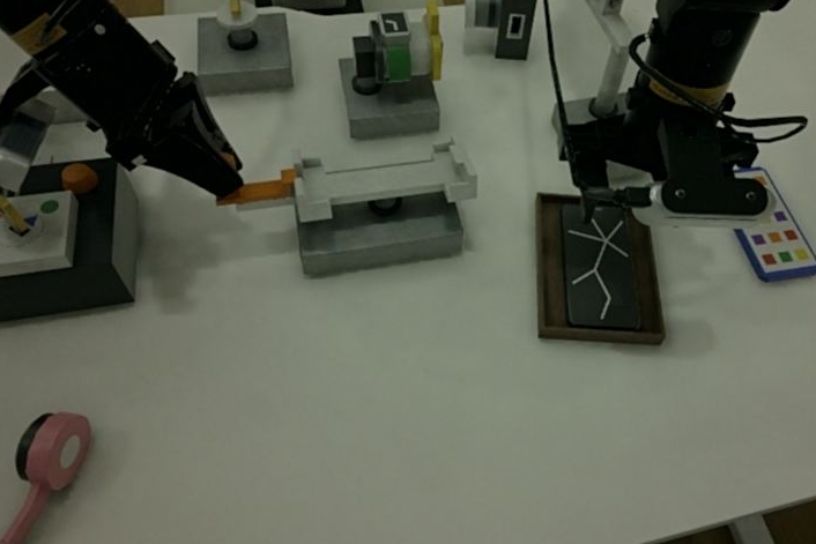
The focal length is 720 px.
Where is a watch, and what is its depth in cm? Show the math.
Position in the image: (388, 20)
Edge pixels: (392, 10), (402, 80)
Span in the image = √((402 − 392)² + (80 − 10)²) = 71 px
Actual span ≈ 6.1 cm
Depth = focal length × actual span ÷ span in the image = 720 × 6.1 ÷ 71 = 61.9 cm
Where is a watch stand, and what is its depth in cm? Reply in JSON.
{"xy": [370, 88], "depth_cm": 65.9}
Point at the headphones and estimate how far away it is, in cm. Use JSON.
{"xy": [62, 439], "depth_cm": 44.2}
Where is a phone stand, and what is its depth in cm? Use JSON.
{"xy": [342, 216], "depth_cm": 57.7}
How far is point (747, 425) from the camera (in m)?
0.54
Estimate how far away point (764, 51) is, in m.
0.80
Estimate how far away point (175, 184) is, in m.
0.61
